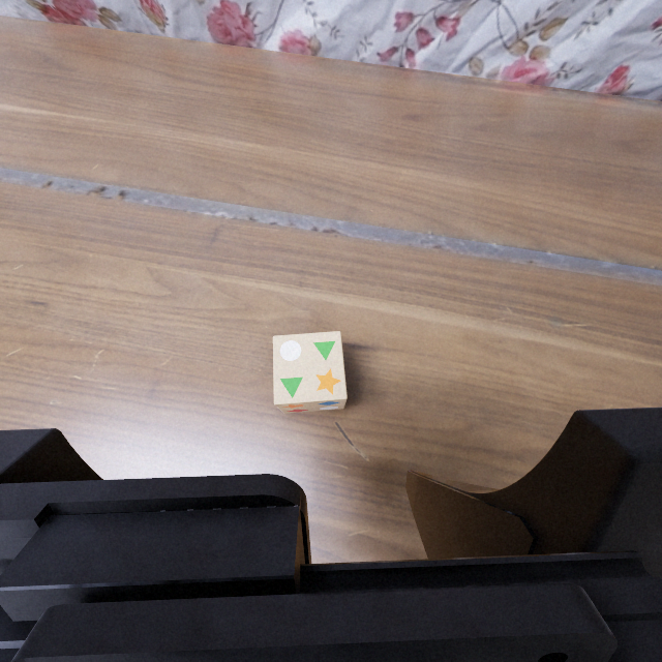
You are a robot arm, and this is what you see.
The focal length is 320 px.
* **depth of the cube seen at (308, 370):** 9 in
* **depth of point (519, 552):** 3 in
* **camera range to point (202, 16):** 16 in
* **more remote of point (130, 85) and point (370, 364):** point (130, 85)
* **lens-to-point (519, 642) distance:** 1 in
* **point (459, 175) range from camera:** 14 in
